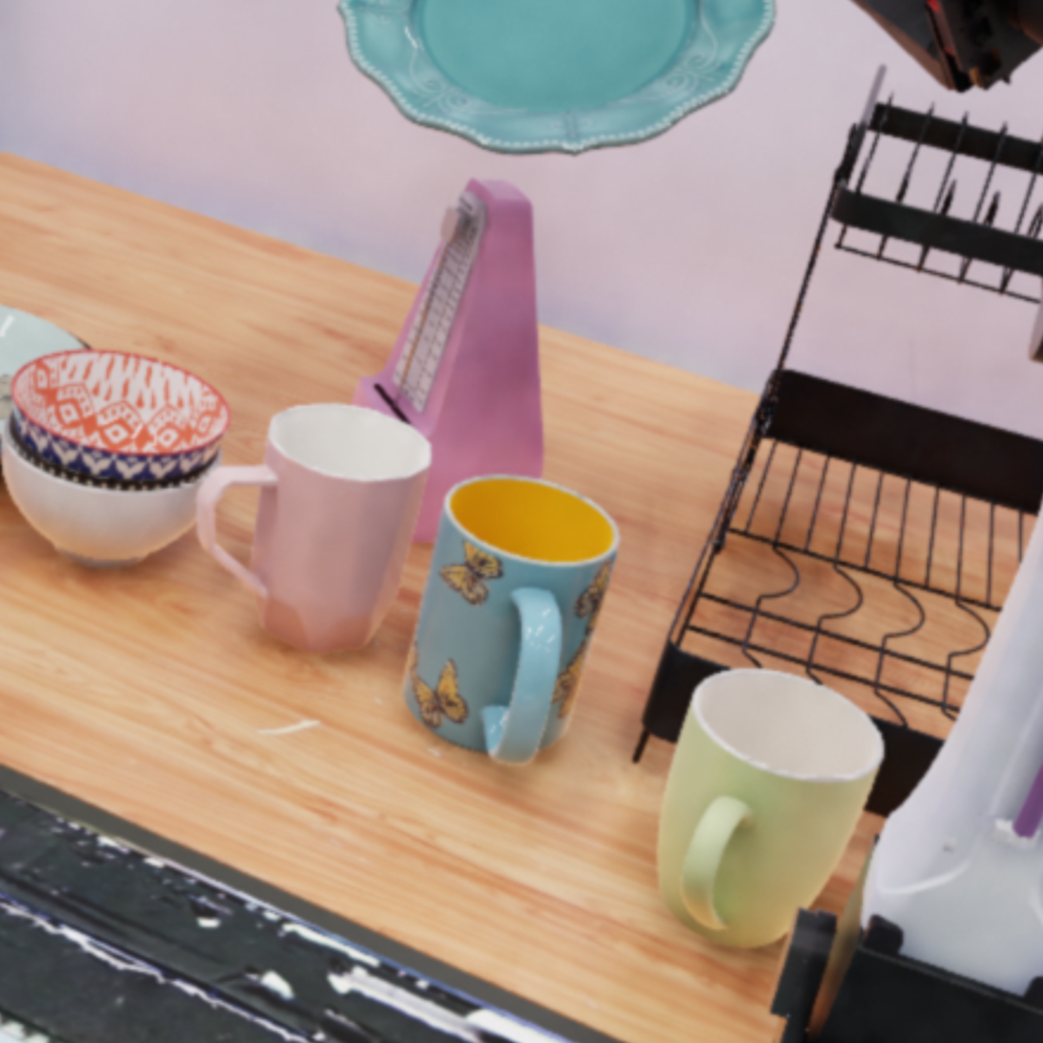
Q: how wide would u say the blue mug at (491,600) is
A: Something like 85 mm.
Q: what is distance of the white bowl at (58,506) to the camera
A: Close to 985 mm.
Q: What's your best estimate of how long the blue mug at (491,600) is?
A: around 139 mm
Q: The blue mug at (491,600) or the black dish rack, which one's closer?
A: The blue mug is nearer.
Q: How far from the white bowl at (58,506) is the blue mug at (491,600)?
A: Roughly 238 mm in a straight line.
